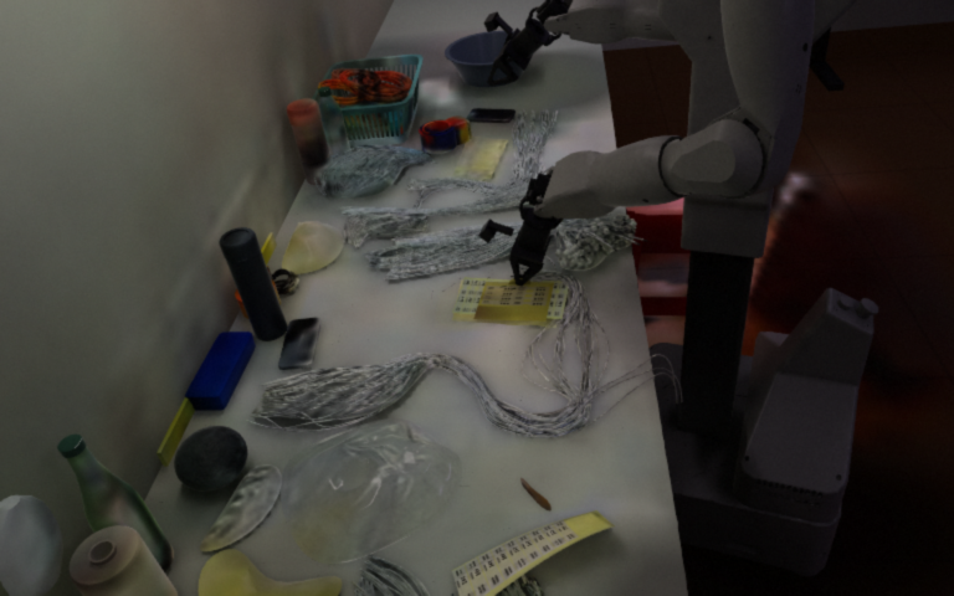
<question>Looking at the picture, what's the actual width of the clear plastic bag at [372, 492]?</question>
<answer>0.28 m</answer>
<question>Can you estimate how wide the yellow tag sheet at [524, 307] actually is?</question>
<answer>0.14 m</answer>
<question>Guess how far the dark grey vacuum flask at [267, 309] is from the lens.</question>
<answer>1.47 m</answer>
<question>Please give distance of the clear plastic bag at [372, 492] from the yellow tag sheet at [524, 307].</question>
<answer>0.51 m</answer>
